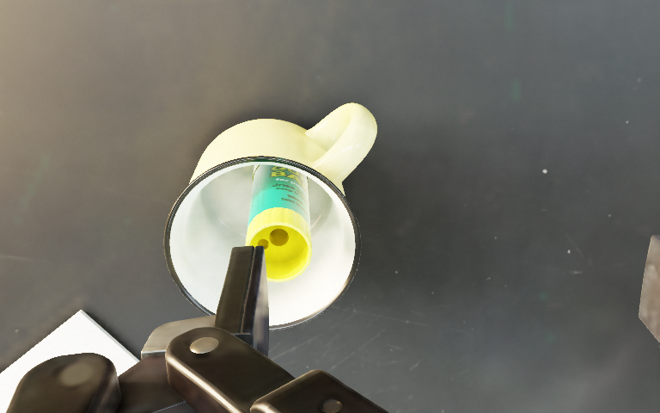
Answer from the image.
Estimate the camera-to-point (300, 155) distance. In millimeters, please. 357
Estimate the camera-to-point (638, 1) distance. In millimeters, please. 400
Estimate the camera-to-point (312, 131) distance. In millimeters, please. 397
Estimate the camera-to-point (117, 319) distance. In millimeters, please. 461
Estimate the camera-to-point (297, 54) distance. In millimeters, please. 401
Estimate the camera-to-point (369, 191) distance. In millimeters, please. 436
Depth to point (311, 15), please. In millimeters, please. 393
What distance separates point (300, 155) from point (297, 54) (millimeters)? 74
